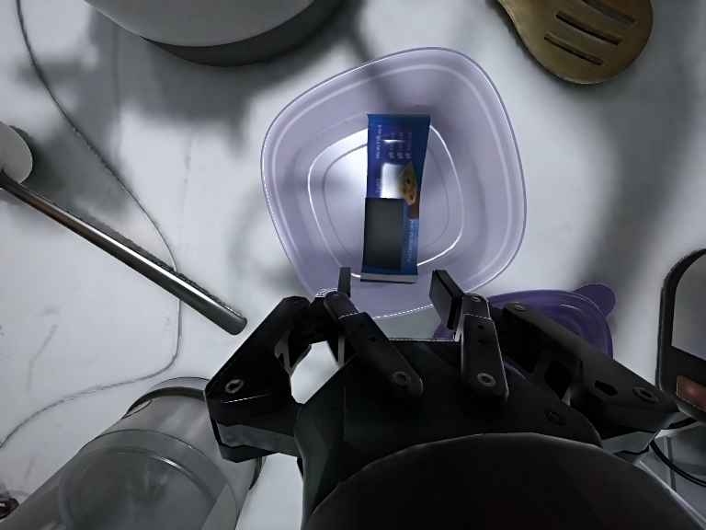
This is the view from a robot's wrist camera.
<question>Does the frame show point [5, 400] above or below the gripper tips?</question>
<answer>below</answer>
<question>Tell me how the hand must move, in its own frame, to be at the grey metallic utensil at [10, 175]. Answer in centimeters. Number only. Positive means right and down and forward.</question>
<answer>[-30.9, -6.3, 6.5]</answer>
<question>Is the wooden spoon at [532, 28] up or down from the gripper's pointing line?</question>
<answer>up</answer>
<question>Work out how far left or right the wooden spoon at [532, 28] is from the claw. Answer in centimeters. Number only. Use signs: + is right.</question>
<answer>10.8</answer>
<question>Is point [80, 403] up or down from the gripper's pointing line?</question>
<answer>down</answer>
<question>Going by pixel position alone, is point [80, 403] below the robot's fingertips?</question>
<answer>yes</answer>
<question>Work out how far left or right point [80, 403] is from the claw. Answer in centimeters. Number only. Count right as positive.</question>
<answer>-33.3</answer>
